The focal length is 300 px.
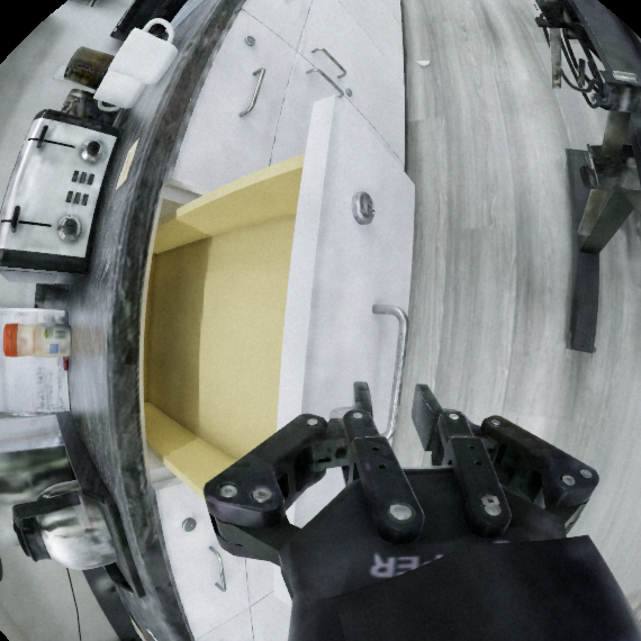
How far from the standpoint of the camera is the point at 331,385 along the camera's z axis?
19.3 cm

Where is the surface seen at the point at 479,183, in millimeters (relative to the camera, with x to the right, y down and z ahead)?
(524, -471, 844)

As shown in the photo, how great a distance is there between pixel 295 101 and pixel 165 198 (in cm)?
32.8

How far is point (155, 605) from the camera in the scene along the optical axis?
0.270m

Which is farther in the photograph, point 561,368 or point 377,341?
point 561,368

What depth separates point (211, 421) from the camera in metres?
0.398

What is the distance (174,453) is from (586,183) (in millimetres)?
569

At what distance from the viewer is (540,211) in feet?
2.369

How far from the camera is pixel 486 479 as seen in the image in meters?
0.069

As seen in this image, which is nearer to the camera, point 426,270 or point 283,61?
point 283,61

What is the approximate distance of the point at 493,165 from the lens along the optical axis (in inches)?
32.04

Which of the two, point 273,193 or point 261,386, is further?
point 261,386

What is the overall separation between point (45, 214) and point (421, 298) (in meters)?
0.997

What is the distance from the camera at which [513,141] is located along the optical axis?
765mm

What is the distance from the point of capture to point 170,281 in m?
0.503

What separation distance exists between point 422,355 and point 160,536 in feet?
2.849

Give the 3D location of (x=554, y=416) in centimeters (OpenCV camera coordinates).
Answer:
(68.7, 26.7, 66.0)

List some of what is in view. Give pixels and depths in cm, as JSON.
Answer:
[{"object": "silver coffee pot", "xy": [86, 538], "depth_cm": 26.6}, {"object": "open drawer", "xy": [207, 149], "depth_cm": 35.6}, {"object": "base cabinet door", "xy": [375, 81], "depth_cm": 71.7}, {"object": "closed drawer", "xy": [283, 17], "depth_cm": 40.8}]
